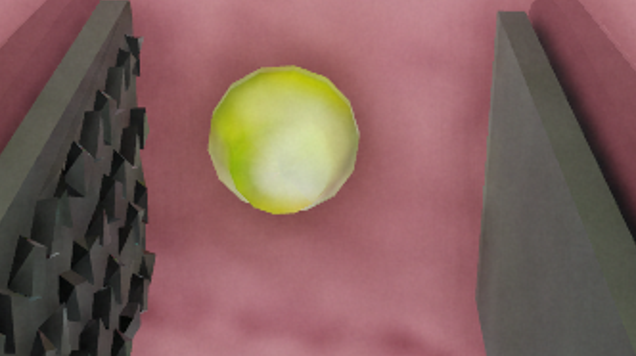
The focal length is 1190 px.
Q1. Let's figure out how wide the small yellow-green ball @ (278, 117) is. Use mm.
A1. 12

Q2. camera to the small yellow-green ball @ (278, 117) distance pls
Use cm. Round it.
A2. 9

